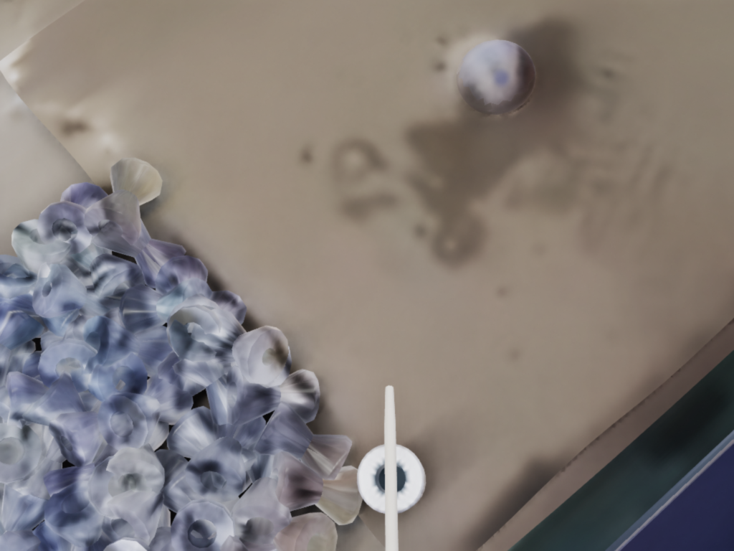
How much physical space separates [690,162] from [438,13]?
0.076 m

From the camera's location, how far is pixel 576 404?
165mm

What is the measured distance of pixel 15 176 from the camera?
19.9 cm

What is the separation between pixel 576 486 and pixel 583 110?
92 millimetres

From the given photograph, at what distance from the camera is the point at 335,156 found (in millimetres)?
186

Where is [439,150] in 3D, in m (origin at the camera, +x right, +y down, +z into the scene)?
(0.018, -0.031, 0.184)

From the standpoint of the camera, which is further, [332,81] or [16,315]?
[332,81]

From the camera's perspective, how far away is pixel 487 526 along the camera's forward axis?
158mm

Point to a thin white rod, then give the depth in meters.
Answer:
(393,500), 0.120 meters

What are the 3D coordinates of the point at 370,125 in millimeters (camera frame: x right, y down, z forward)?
(1, -38, 188)

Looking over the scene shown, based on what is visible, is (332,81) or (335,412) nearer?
(335,412)

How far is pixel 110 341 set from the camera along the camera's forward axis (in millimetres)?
160

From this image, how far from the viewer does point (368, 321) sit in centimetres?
17.3

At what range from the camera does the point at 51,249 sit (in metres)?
0.171

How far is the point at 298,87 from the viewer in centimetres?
19.3

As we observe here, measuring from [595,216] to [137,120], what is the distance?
0.398ft

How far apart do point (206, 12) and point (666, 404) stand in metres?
0.159

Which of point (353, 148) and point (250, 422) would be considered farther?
point (353, 148)
